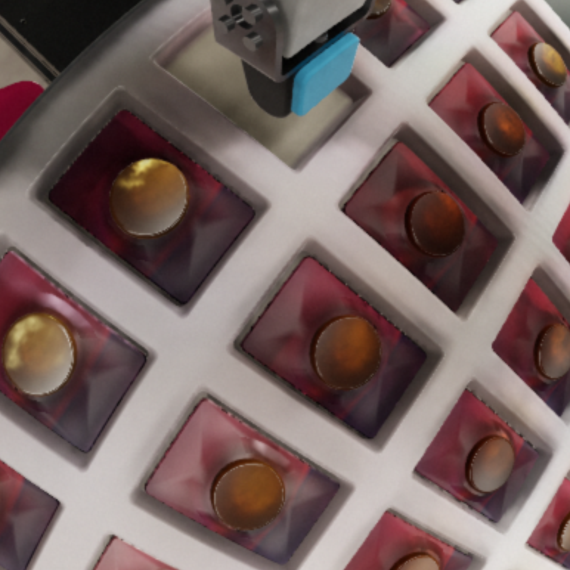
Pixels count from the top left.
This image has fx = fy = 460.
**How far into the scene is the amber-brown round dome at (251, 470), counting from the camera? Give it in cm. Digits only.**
12

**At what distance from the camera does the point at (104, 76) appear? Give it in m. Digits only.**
0.11

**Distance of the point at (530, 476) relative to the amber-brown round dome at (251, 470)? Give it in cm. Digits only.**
11

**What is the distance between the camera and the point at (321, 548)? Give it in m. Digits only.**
0.12

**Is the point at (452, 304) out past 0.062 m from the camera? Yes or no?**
yes

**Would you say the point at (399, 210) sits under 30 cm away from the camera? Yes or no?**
yes

